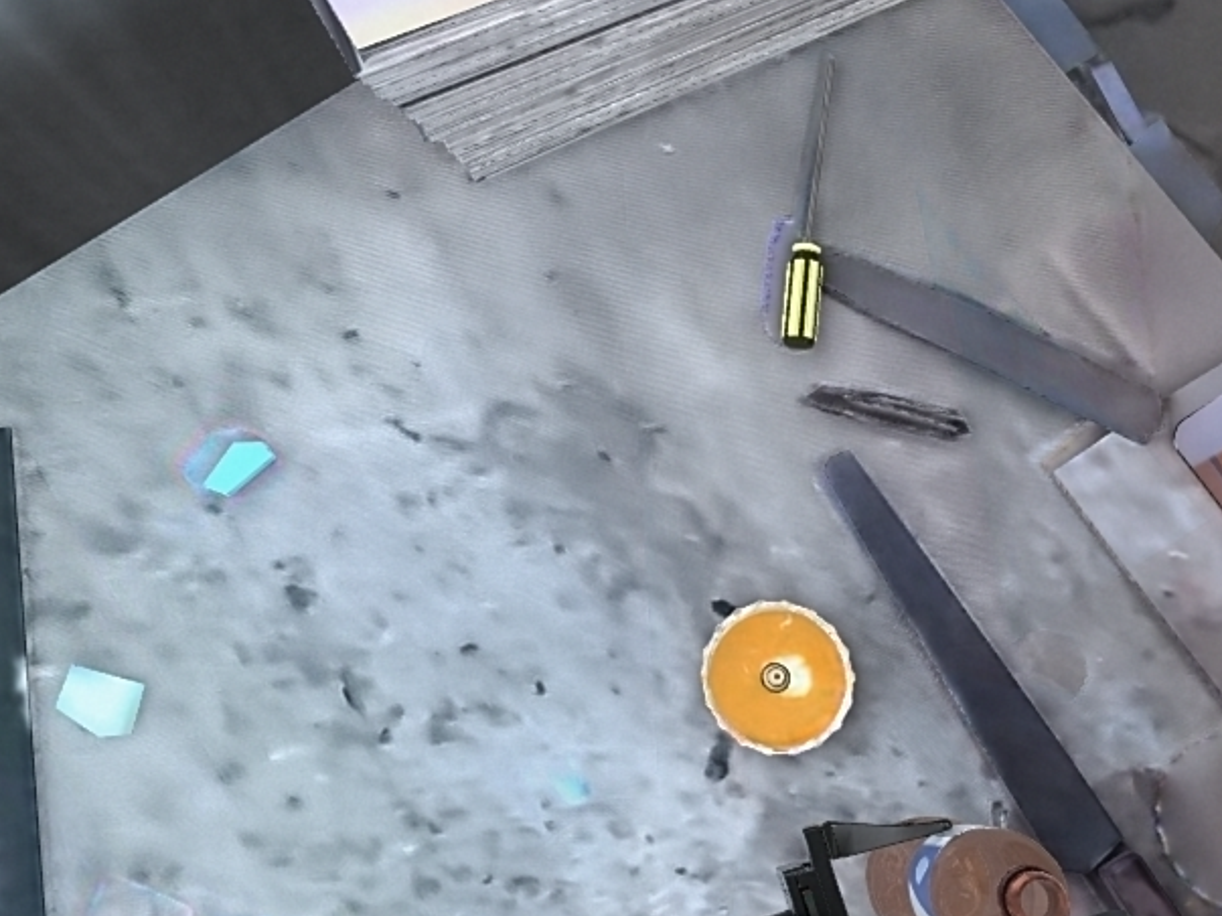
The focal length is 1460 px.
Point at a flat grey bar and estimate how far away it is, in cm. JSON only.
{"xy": [898, 307], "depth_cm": 107.2}
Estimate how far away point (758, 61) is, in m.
1.150
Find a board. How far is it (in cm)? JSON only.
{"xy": [1186, 596], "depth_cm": 98.3}
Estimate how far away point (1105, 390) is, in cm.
102.3
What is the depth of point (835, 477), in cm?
104.6
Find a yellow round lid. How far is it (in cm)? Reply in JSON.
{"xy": [760, 655], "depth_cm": 101.5}
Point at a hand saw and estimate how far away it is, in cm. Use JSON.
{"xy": [965, 647], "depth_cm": 99.7}
